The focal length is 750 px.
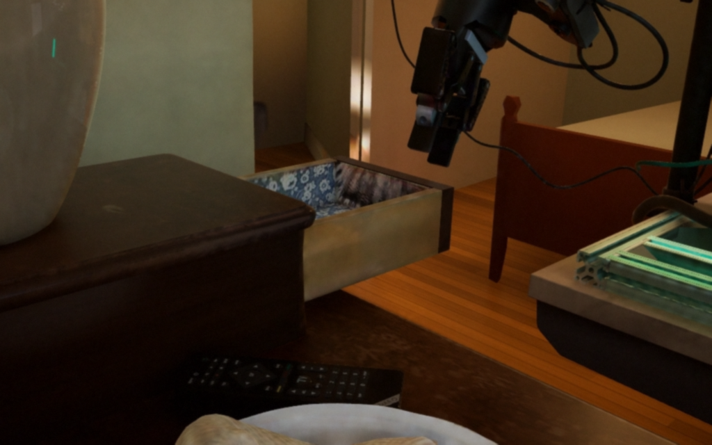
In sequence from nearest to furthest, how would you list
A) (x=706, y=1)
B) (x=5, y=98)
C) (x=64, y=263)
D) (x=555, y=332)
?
(x=5, y=98), (x=64, y=263), (x=555, y=332), (x=706, y=1)

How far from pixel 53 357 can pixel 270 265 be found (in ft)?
0.59

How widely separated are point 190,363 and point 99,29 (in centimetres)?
24.6

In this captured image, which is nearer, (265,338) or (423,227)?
(265,338)

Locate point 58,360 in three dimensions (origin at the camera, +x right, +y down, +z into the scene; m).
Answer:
(-0.198, 0.092, 0.503)

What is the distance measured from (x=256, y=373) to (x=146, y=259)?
0.11 m

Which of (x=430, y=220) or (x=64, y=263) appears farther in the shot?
(x=430, y=220)

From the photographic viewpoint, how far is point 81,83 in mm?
501

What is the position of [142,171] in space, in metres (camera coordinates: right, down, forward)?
(-0.199, -0.047, 0.702)

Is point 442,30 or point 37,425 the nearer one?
point 37,425

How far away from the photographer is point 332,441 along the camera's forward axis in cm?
47.0

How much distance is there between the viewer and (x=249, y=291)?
0.60 m

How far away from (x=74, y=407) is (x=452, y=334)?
208.8 cm

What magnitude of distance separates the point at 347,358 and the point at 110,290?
205mm

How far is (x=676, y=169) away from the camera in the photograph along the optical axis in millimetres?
1060

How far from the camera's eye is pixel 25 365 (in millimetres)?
487

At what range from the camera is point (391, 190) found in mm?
844

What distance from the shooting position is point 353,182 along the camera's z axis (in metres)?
0.89

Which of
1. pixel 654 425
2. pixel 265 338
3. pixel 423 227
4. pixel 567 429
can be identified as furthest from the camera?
pixel 654 425

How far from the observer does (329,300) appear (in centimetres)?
73.4

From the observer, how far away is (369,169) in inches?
34.02

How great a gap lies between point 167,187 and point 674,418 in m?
1.85

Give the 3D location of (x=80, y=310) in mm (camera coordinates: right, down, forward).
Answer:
(-184, 59, 505)
